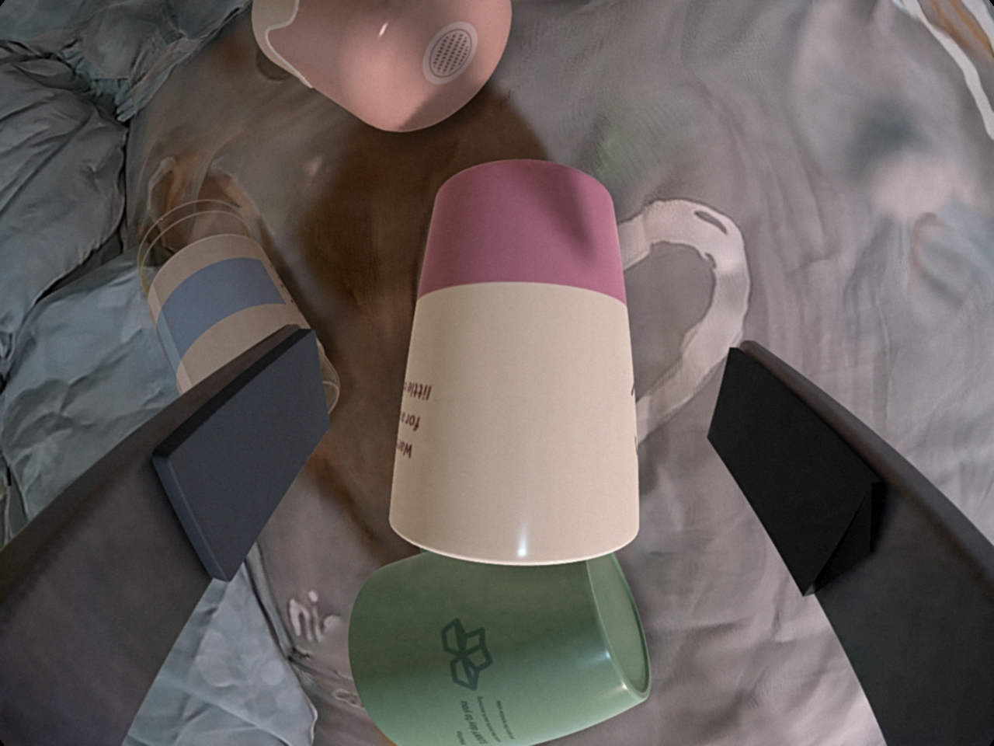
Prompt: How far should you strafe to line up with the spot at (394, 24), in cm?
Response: 4.0 centimetres to the left

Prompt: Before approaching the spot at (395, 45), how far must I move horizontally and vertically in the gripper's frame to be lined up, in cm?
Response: 4.1 centimetres to the left and 8.8 centimetres up

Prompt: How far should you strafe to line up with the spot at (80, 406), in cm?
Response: 32.0 centimetres to the left

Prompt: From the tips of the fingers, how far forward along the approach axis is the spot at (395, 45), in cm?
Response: 7.2 centimetres

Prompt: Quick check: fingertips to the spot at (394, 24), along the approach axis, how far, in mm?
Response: 66 millimetres

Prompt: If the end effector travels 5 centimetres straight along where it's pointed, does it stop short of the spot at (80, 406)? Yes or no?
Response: yes

